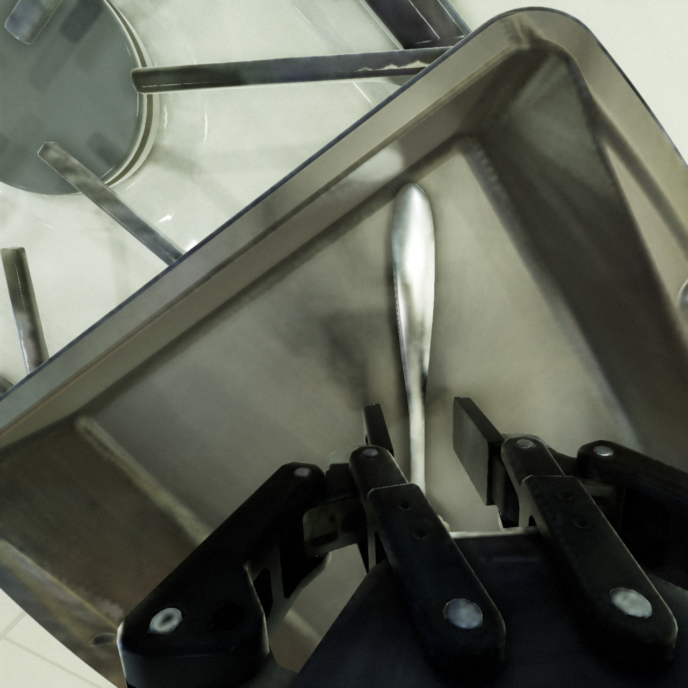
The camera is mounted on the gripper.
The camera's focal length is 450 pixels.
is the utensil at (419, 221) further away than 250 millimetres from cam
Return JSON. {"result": false}
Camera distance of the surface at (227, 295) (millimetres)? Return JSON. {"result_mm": 150}
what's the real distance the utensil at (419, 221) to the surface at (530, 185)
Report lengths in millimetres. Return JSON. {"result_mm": 35}
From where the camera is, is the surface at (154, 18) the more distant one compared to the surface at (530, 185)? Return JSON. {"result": true}
